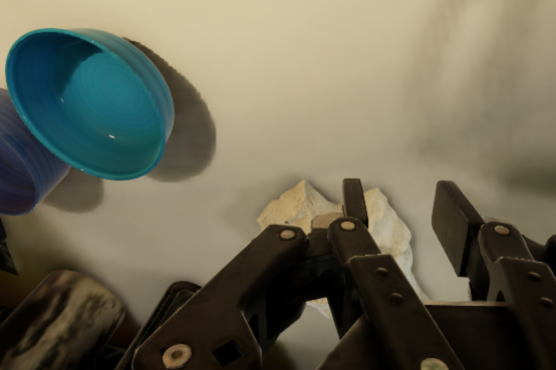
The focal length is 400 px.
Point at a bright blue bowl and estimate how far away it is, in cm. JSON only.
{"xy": [112, 138], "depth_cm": 33.3}
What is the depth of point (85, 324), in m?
0.446
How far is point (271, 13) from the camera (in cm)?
25.7
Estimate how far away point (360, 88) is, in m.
0.273
